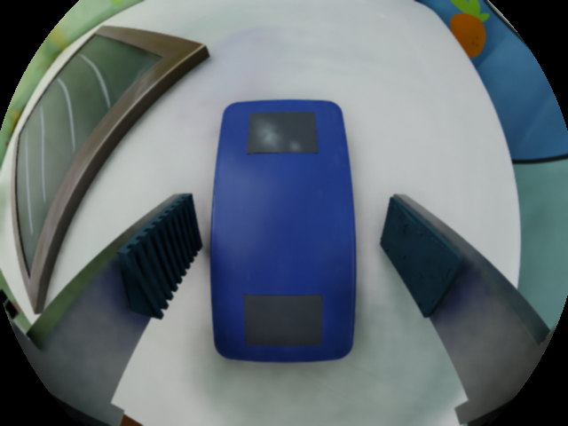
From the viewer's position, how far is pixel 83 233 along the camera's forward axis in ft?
0.315

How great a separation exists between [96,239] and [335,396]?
0.177 m

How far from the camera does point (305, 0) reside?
0.455 feet

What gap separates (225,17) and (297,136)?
7.43 inches

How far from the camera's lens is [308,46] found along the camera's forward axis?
0.119 metres

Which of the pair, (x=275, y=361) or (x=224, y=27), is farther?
(x=224, y=27)

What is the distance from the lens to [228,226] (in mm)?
72

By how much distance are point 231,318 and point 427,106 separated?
0.175 metres

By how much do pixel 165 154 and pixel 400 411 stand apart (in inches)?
8.83

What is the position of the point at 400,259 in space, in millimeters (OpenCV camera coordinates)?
(41, 16, 62)

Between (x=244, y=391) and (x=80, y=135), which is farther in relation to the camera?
(x=80, y=135)

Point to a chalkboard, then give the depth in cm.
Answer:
(89, 98), 11.0 cm

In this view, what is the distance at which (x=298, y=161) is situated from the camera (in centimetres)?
7.6

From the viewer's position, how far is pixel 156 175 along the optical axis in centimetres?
10.1

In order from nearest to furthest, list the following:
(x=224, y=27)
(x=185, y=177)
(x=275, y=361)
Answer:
(x=275, y=361)
(x=185, y=177)
(x=224, y=27)

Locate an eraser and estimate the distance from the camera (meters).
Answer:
[260,311], 0.066 meters

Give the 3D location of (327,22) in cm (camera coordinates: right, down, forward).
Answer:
(4.1, -17.7, 12.7)

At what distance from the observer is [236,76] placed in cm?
11.3

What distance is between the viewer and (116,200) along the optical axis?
0.100 metres
